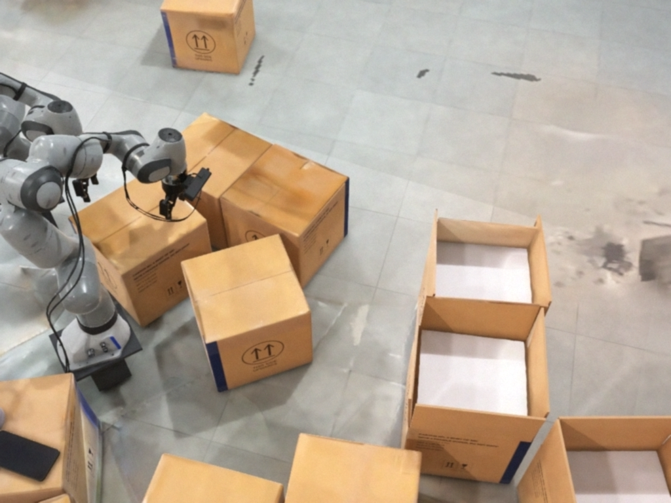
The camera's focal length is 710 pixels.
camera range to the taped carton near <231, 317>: 215 cm.
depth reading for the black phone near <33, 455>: 186 cm.
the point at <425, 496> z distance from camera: 214 cm.
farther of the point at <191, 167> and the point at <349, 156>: The point at <349, 156>.
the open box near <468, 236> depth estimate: 226 cm.
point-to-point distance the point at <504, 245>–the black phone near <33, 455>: 152 cm.
